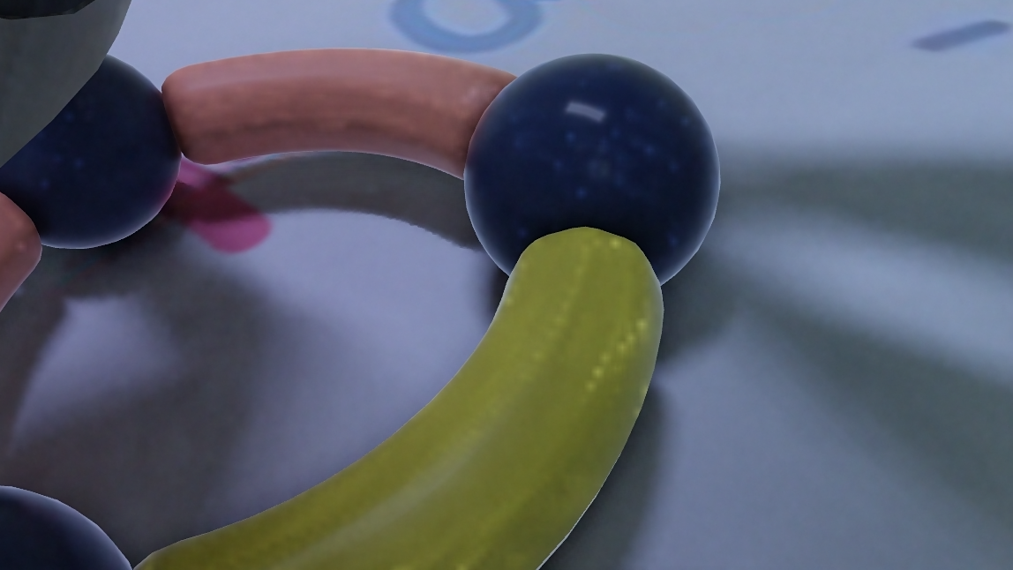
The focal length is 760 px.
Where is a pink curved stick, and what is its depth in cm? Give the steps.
Location: (332, 114)
Endpoints: (335, 150), (341, 47)
Size in pixels = √((341 − 335)² + (150 − 47)²) = 103 px
Actual size ≈ 1.8 cm
Distance from the camera = focal length × actual size / size in pixels = 760 × 1.8 / 103 = 13.3 cm
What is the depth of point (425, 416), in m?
0.074
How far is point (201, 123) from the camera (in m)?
0.132
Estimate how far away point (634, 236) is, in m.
0.093
